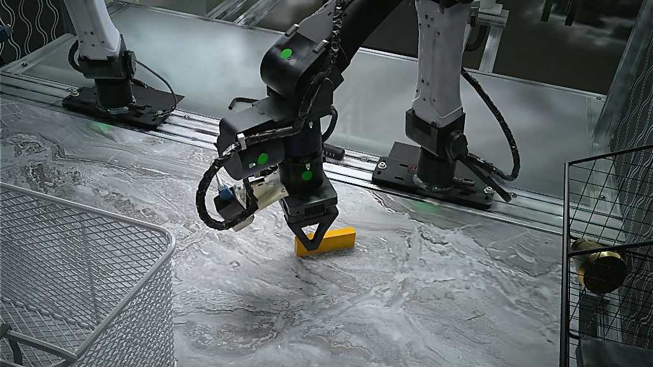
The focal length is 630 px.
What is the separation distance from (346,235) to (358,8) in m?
0.337

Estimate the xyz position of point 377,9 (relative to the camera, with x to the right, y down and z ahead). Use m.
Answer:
(0.058, -0.200, 0.724)

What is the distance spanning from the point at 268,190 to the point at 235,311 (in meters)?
0.162

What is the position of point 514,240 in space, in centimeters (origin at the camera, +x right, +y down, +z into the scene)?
(28.8, 8.7, 96.2)

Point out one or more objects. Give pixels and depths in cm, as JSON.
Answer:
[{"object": "large black wire basket", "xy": [565, 232], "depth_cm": 43.8}, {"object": "white mesh basket", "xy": [165, 352], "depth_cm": 35.7}]

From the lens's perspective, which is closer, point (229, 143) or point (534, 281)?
point (229, 143)

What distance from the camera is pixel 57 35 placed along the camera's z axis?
1417 mm

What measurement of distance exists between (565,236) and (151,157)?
797 mm

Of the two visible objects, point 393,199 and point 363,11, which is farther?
point 393,199

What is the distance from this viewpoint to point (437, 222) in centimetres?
98.6

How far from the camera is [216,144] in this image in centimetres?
74.1

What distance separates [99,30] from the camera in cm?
99.9

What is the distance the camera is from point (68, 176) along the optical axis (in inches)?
40.03

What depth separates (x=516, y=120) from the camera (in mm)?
1253

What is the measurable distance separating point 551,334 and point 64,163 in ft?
2.615

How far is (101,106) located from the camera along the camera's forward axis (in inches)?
45.46

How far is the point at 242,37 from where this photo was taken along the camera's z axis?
58.42 inches

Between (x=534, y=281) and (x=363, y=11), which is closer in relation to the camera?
(x=363, y=11)
